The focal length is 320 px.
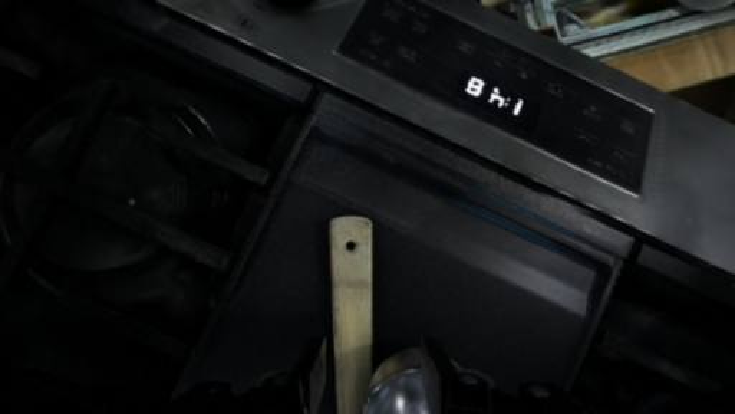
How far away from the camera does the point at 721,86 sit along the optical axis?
3.927 feet

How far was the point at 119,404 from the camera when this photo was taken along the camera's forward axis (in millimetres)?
206

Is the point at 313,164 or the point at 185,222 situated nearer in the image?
the point at 313,164

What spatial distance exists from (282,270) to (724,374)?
365 millimetres

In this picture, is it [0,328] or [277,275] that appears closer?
[277,275]

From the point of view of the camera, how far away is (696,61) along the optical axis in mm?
449

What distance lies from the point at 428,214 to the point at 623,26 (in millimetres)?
430

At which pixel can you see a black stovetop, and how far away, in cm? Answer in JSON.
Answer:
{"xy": [42, 385], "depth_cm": 19.5}

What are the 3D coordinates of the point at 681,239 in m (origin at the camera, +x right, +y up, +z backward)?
(0.228, -0.023, -0.230)

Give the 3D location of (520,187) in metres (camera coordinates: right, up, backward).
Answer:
(0.101, 0.013, -0.210)

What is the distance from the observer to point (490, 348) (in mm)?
209

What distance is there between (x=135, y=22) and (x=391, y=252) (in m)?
0.221

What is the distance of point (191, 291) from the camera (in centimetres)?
25.0

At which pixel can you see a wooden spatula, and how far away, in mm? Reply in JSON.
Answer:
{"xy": [346, 293], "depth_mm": 196}

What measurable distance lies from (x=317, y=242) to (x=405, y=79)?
135mm

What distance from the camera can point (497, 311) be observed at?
0.210 m

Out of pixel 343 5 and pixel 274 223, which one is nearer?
pixel 274 223

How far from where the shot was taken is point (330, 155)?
214mm

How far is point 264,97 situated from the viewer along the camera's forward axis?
0.754ft
